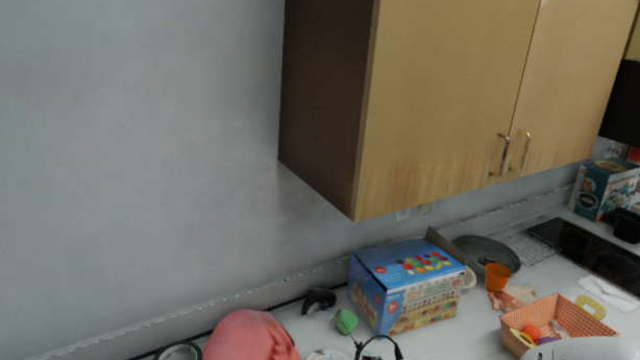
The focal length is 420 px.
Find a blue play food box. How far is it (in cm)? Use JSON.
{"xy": [389, 294], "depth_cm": 114.7}
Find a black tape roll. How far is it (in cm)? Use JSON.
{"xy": [168, 357], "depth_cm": 100.2}
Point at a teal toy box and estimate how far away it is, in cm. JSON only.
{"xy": [596, 183], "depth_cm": 188.3}
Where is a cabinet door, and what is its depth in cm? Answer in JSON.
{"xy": [571, 20], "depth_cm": 100.2}
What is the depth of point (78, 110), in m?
0.841
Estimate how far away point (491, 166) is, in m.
1.024
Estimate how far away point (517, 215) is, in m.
1.846
